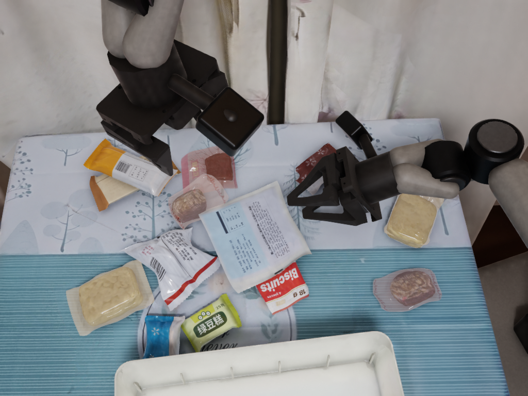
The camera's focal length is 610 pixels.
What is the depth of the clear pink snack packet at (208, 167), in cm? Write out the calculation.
Actual size ≈ 8.3 cm
Edge pixels: (181, 167), (234, 167)
Size in the image = 234 − 181 = 53 px
Distance = focal length × actual size ÷ size in the image = 610 × 8.3 ÷ 53 = 95.5 cm
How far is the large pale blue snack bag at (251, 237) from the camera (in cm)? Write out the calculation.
Actual size ≈ 12.0 cm
Edge pixels: (217, 254), (293, 219)
Size in the image = √((293 − 217)² + (254 − 219)²) = 84 px
Distance = focal length × actual size ÷ size in the image = 610 × 12.0 ÷ 84 = 87.1 cm
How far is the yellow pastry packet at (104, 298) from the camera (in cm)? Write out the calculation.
Actual size ≈ 10.8 cm
Edge pixels: (71, 314), (147, 280)
Size in the image = √((147 − 71)² + (314 − 280)²) = 83 px
Distance = focal length × actual size ÷ size in the image = 610 × 10.8 ÷ 83 = 79.4 cm
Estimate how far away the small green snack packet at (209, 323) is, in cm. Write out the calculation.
Actual size ≈ 7.4 cm
Edge pixels: (187, 337), (235, 308)
Size in the image = √((235 − 187)² + (337 − 308)²) = 56 px
Distance = focal length × actual size ÷ size in the image = 610 × 7.4 ÷ 56 = 80.6 cm
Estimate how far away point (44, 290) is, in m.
0.848
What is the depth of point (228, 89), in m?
0.506
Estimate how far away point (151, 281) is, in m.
0.855
